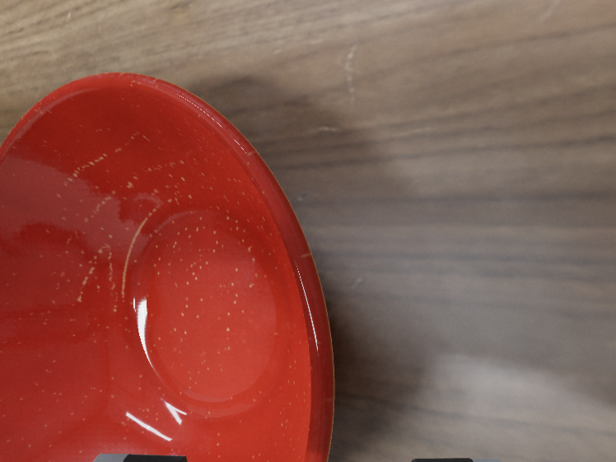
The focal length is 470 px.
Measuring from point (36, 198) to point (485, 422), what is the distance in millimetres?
176

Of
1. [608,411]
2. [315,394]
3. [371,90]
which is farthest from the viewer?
[371,90]

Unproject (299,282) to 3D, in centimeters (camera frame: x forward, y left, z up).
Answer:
(10.6, 0.2, -1.2)

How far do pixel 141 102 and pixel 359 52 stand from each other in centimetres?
7.1

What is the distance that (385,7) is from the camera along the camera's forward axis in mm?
151

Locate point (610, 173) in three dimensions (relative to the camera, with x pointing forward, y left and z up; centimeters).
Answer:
(12.3, -7.7, 1.5)

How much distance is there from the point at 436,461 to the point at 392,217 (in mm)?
84

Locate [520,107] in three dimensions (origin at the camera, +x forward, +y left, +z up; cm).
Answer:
(13.3, -5.9, 3.4)

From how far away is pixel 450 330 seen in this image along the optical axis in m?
0.144

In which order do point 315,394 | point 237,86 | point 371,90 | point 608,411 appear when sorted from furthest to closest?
1. point 237,86
2. point 371,90
3. point 608,411
4. point 315,394

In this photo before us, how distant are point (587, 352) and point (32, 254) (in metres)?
0.198

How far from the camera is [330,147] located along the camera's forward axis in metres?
0.162

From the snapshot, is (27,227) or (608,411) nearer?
(608,411)

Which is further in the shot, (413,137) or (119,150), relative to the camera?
(119,150)

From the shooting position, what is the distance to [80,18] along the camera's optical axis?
0.744ft

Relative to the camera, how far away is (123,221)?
0.197 metres

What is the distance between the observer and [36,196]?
0.594ft

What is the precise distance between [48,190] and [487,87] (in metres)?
0.160

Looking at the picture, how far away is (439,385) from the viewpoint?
146 millimetres

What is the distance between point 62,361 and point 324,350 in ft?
0.475

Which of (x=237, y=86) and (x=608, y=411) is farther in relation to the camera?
(x=237, y=86)

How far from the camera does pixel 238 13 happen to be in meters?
0.180

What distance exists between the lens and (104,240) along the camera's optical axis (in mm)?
199
